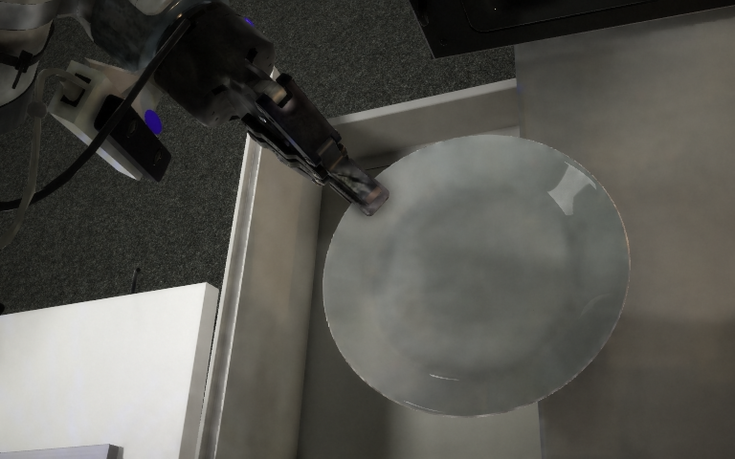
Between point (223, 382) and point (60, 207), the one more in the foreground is point (223, 382).
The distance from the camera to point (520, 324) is 0.445 m.
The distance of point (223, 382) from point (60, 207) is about 1.733 m.
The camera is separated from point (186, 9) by 0.499 m.
